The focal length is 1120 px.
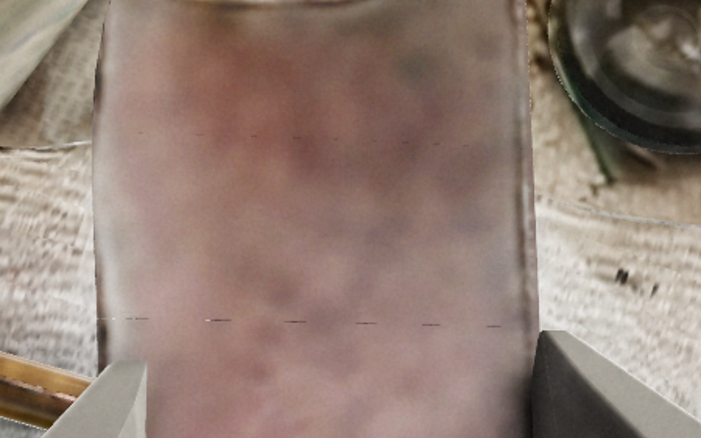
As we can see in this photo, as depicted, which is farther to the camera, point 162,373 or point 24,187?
point 24,187

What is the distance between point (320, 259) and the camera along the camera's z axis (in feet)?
0.398

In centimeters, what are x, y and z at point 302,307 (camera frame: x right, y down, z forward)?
(-0.5, 0.9, 12.0)

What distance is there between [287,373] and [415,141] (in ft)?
0.096

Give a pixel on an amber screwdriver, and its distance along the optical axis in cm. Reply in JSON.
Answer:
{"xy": [27, 392], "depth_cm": 22.9}

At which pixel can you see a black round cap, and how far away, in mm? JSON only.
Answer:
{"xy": [667, 72], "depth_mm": 261}

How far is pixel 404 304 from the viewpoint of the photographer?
0.123 m

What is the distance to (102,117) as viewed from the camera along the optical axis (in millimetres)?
120

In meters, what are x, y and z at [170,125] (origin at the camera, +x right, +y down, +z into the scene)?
(-0.020, -0.010, 0.121)

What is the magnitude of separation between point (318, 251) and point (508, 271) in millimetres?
22

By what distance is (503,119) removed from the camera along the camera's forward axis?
12.9 cm

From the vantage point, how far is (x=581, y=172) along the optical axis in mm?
259

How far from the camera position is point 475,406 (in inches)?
4.88

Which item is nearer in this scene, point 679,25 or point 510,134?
point 510,134

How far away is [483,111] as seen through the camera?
0.420ft

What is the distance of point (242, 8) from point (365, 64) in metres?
0.015

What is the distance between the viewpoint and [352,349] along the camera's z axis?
0.396 ft

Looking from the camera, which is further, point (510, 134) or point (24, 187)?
point (24, 187)

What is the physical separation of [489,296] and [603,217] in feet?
0.455
